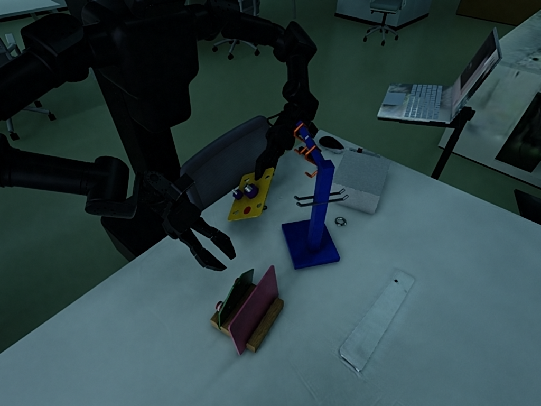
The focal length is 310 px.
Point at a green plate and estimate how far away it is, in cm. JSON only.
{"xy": [232, 299], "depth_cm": 68.8}
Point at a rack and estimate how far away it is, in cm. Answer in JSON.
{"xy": [272, 315], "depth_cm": 72.0}
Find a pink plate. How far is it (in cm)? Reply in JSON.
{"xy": [259, 300], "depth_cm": 68.1}
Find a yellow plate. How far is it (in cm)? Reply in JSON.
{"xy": [262, 183], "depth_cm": 90.5}
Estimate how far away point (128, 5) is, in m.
0.74
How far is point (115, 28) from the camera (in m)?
0.77
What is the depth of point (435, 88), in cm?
123.4
